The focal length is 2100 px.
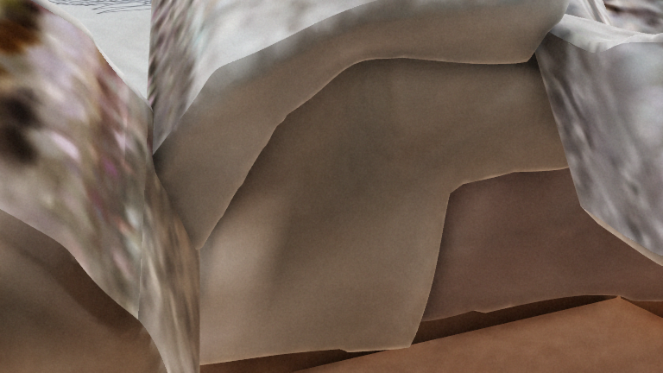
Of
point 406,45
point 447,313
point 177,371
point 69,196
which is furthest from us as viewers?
point 447,313

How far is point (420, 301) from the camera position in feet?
1.454

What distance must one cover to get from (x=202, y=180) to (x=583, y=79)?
71 mm

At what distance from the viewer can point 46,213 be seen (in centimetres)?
32.7

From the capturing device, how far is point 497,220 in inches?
17.92

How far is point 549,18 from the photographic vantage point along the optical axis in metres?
0.389

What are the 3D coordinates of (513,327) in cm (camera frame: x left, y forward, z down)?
(-4.4, 51.1, 3.4)

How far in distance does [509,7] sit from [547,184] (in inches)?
3.52

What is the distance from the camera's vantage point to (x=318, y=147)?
0.414 metres

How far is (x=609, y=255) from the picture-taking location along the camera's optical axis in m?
0.472

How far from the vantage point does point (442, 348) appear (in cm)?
49.9

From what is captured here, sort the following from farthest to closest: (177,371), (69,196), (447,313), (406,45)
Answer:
(447,313), (406,45), (177,371), (69,196)

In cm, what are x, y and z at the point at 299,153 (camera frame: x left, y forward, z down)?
(0.6, 41.1, -0.7)

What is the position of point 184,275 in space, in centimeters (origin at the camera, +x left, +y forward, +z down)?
(2.7, 38.2, 1.6)

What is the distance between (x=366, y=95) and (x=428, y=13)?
45 millimetres

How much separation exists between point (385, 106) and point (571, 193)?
0.218ft

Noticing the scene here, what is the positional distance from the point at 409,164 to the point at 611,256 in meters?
0.070

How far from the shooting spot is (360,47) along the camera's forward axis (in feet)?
1.257

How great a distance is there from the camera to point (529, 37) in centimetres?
39.5

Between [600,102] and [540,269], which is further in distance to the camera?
[540,269]

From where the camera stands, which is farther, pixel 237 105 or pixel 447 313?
pixel 447 313

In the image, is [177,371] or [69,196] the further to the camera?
[177,371]

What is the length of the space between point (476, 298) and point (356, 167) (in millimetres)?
55
